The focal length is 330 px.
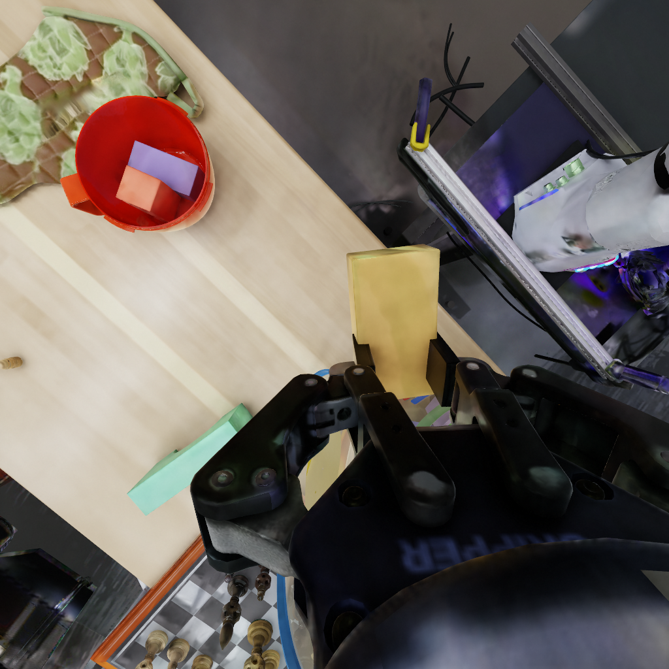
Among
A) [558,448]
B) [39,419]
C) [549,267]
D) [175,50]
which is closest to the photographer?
[558,448]

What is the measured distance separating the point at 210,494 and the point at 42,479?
565 millimetres

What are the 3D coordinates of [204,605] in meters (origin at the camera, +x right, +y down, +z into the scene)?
(-0.186, 0.390, 0.472)

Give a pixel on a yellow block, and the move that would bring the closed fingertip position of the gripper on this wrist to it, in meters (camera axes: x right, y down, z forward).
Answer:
(388, 289), offset (-0.006, -0.027, -0.027)

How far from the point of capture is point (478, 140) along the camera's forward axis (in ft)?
1.92

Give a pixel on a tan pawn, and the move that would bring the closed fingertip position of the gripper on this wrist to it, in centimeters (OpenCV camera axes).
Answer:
(181, 649), offset (-24.6, 43.8, 29.5)

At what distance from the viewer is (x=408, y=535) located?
67mm

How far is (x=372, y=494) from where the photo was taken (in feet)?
0.25

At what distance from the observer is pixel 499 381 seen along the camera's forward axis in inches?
4.92

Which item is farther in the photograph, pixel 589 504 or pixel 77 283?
pixel 77 283

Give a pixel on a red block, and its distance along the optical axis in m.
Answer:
(149, 187), 0.355 m

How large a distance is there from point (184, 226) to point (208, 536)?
15.11 inches

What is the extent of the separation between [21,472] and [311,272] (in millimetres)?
488

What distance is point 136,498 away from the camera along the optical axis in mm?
394

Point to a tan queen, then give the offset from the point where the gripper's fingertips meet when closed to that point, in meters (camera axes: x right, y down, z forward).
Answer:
(260, 626), offset (-0.136, 0.411, 0.300)

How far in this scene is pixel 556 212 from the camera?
494mm

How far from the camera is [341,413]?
12.6 centimetres

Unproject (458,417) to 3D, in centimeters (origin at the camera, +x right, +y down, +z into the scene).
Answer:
(4.5, 3.1, 12.1)

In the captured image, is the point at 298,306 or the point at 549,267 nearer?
the point at 298,306

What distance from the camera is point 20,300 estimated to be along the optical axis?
434mm

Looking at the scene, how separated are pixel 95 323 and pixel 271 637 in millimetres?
509
